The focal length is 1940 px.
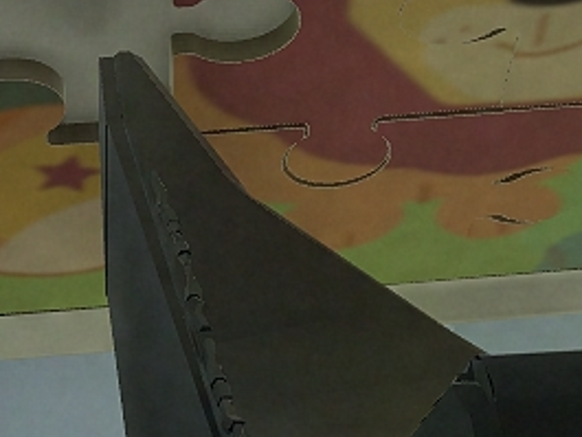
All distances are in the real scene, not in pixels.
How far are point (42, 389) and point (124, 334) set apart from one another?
90 mm

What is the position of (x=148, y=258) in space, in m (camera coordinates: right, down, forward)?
(-0.008, 0.002, 0.105)

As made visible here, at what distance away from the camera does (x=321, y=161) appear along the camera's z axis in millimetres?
176

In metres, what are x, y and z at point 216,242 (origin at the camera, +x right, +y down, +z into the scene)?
(-0.004, 0.001, 0.103)

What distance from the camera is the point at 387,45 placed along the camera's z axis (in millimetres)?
162

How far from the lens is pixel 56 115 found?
0.540ft

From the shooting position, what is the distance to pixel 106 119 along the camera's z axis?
0.129 m

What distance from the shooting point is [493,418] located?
3.6cm

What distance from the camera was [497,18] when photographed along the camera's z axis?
16.1 centimetres

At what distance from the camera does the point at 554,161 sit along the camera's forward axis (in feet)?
0.596

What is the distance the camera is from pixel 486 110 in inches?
6.82

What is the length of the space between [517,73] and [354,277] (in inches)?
2.91

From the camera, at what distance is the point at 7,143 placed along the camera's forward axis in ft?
0.549

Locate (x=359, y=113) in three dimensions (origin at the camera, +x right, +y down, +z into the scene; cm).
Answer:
(0.6, -0.9, 17.1)
